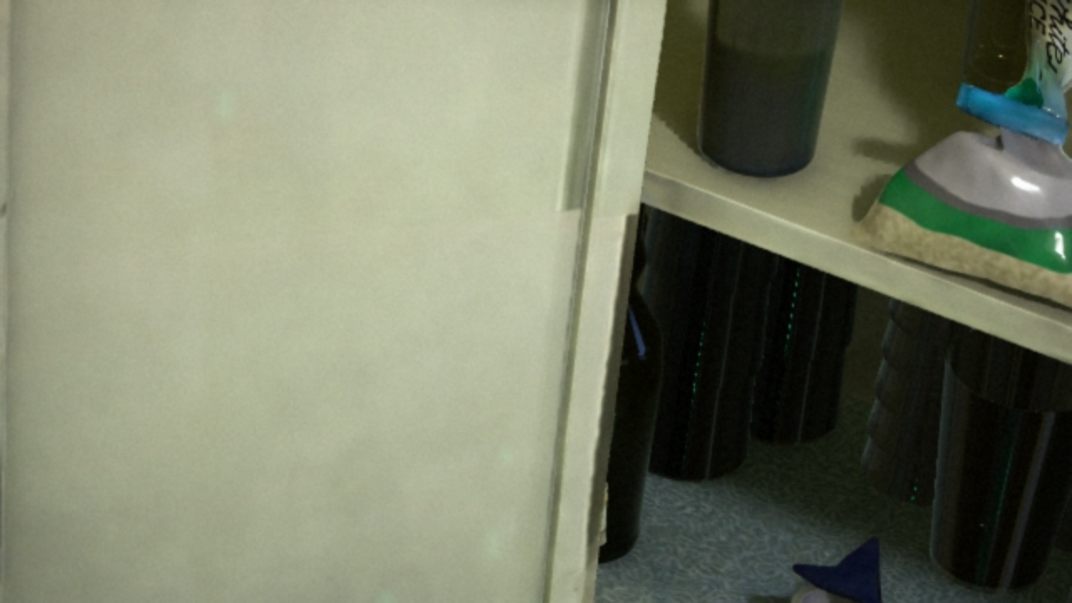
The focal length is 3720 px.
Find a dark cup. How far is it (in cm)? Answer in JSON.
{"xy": [776, 119], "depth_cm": 191.8}
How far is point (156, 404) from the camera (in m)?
1.81
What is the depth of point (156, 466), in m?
1.83
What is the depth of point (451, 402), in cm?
192.0
